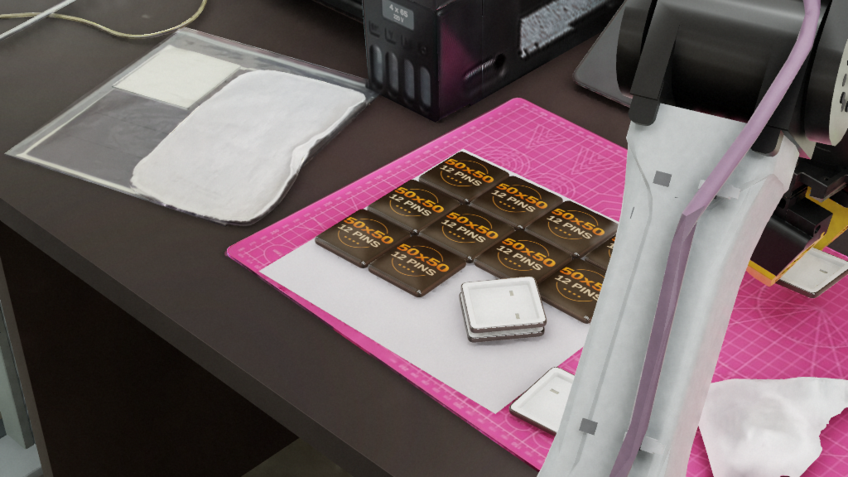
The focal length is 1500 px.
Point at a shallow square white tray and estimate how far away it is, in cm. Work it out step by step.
Position in the image: (495, 297)
Edges: (464, 308), (541, 301)
Apparent size = √((541 − 464)² + (308 − 301)²) = 77 px
True size ≈ 5.0 cm
Distance = focal length × true size ÷ apparent size = 1500 × 5.0 ÷ 77 = 97.4 cm
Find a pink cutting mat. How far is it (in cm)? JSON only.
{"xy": [551, 162], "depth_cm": 114.1}
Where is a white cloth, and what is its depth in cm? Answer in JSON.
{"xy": [226, 179], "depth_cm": 113.0}
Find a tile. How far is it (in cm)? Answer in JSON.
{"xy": [421, 270], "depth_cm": 102.2}
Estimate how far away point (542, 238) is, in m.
1.052
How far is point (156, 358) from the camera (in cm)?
173.1
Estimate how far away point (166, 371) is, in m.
1.752
